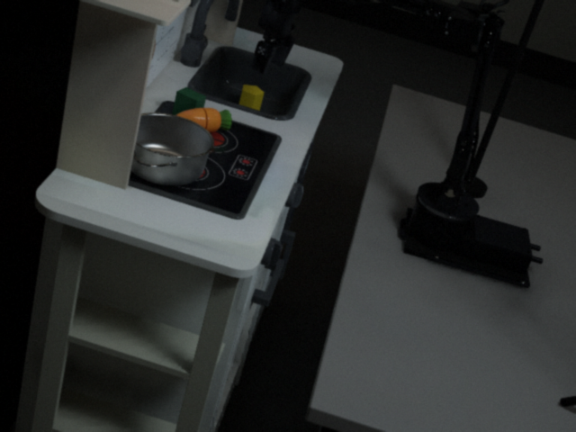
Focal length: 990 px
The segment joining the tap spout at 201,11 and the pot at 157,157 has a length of 0.44 m.
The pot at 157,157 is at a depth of 1.28 m.
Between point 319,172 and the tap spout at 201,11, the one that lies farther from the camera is point 319,172.
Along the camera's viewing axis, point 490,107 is 3.42 m out.
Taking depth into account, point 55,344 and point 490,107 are 2.40 m apart.
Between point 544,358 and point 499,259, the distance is 0.21 m.
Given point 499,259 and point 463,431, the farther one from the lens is point 499,259.
